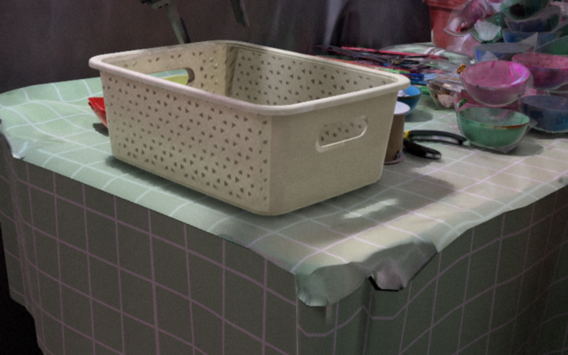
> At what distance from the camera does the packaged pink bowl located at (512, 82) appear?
about 38.4 inches
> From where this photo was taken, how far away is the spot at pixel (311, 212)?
about 29.1 inches
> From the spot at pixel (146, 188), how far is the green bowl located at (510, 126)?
about 16.0 inches
